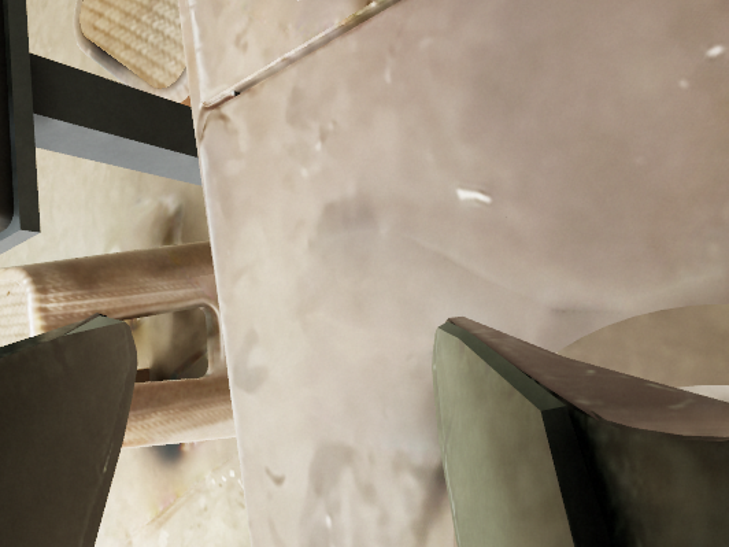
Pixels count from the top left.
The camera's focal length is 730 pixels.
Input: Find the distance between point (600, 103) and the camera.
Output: I'd say 21.3 cm.
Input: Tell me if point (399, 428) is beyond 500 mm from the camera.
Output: no
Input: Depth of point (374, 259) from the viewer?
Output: The camera is 25.4 cm from point (374, 259).
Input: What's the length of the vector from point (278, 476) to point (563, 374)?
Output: The distance is about 21.7 cm.
